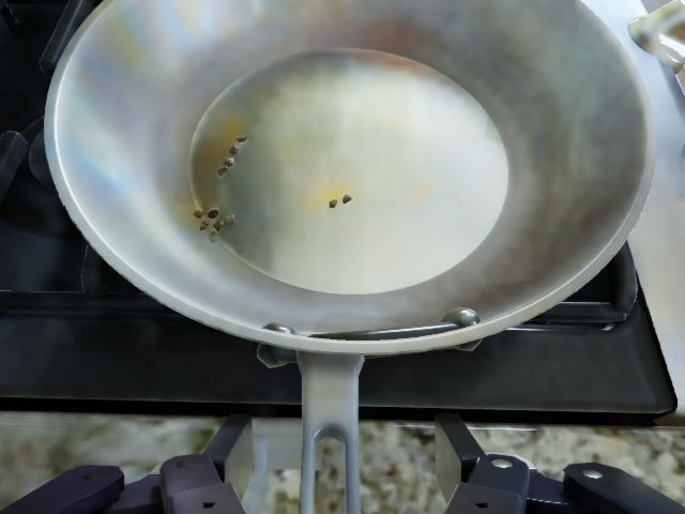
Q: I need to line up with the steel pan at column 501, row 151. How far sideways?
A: Right 89 mm
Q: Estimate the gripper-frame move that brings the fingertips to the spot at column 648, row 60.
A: Right 213 mm; up 200 mm; forward 169 mm
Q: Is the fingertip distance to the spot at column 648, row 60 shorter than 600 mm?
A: Yes
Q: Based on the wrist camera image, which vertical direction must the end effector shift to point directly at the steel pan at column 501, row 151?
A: Up
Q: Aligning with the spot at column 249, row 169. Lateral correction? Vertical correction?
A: Left 50 mm; up 109 mm
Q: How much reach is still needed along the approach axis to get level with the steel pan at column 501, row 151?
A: 105 mm
